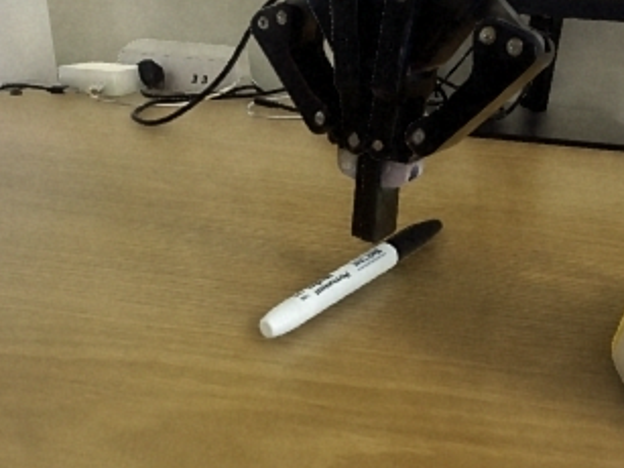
From where the camera stands, is the point at 188,353 or the point at 145,407 closer? -> point at 145,407
Of the point at 588,361 and the white power adapter at pixel 70,76, which sits deeper in the scene? -> white power adapter at pixel 70,76
Find the real distance, not the image one, between the point at 517,324 and the white power adapter at pixel 70,76. Measure in mm. -> 665
In this picture, how far from the camera is the point at 606,135, in mm? -> 573
Check if the point at 139,393 is closer to camera than the point at 61,11. -> Yes.
